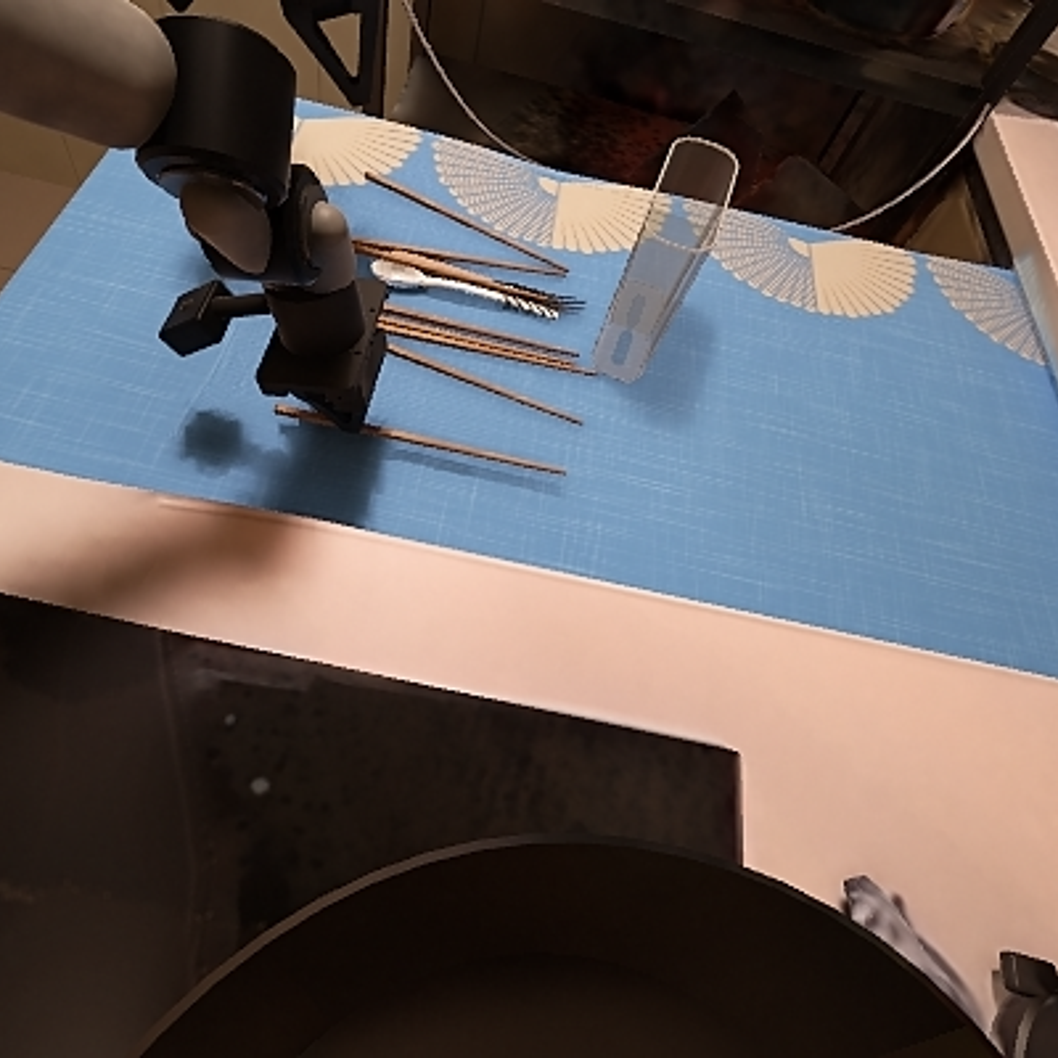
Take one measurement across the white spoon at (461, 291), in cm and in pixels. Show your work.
Real size ≈ 17.6 cm
Edge pixels: (370, 268), (557, 315)
Size in pixels = √((557 - 370)² + (315 - 268)²) = 193 px
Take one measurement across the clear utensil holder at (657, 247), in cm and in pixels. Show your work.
Real size ≈ 5.2 cm
Edge pixels: (632, 248), (697, 273)
Size in pixels = √((697 - 632)² + (273 - 248)²) = 70 px
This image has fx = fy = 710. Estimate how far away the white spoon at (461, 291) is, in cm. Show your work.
Distance = focal length · real size / size in pixels = 710 · 17.6 / 193 = 64.7 cm
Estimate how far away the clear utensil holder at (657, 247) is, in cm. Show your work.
Distance = focal length · real size / size in pixels = 710 · 5.2 / 70 = 52.7 cm
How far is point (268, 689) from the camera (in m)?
0.407
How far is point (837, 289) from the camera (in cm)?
75.3
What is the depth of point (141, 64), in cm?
26.9
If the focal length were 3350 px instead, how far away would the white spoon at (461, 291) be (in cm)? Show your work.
Distance = focal length · real size / size in pixels = 3350 · 17.6 / 193 = 305.5 cm
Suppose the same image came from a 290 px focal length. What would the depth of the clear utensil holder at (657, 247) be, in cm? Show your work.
Distance = focal length · real size / size in pixels = 290 · 5.2 / 70 = 21.5 cm
